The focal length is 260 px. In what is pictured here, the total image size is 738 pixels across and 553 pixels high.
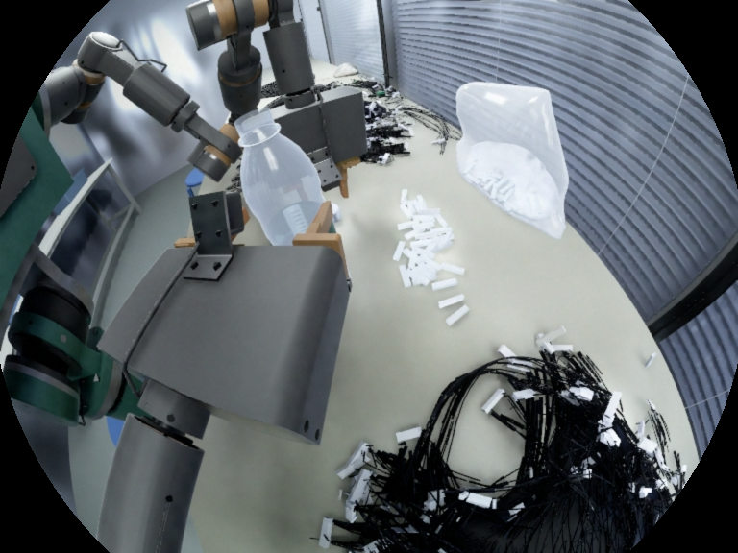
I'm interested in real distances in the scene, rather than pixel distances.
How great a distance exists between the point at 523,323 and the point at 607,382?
14.4 cm

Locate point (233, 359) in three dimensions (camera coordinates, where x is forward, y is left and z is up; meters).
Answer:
(0.085, 0.050, -0.031)

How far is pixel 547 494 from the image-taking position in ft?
0.435

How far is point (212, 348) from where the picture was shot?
8.8 centimetres

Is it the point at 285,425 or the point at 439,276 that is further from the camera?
the point at 439,276

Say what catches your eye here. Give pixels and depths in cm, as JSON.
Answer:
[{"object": "clear plastic water bottle", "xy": [266, 180], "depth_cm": 15.8}]

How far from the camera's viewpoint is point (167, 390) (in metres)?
0.082

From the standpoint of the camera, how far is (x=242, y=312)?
0.101 m

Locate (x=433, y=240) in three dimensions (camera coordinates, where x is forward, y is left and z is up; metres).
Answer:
(0.337, -0.086, 0.048)

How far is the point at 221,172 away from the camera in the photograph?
0.399 metres

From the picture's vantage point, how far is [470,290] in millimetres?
299

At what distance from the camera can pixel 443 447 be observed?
19.9 cm

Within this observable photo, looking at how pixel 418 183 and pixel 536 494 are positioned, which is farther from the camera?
pixel 418 183

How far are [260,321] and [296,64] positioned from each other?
25.3 cm

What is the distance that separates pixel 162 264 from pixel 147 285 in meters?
0.019

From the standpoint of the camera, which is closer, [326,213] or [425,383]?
[326,213]

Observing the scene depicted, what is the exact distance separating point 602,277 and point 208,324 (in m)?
0.457

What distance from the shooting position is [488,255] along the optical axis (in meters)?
0.325
